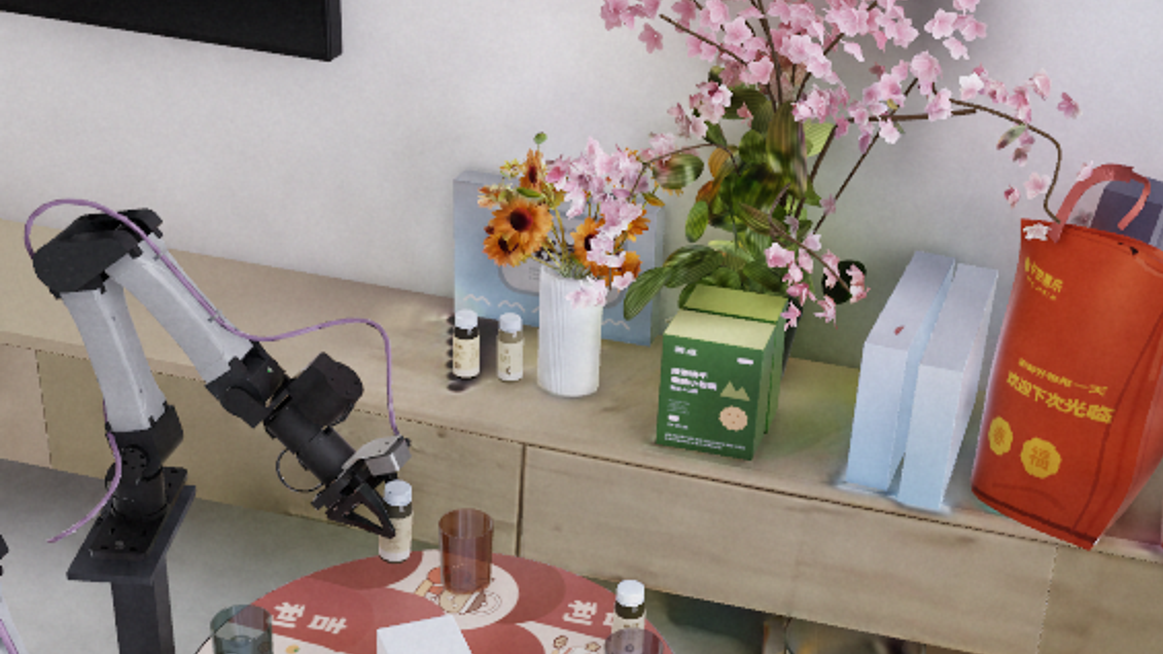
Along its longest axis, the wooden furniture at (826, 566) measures 3 feet.
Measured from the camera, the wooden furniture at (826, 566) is 8 feet away.
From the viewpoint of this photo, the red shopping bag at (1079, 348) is 8 feet away.
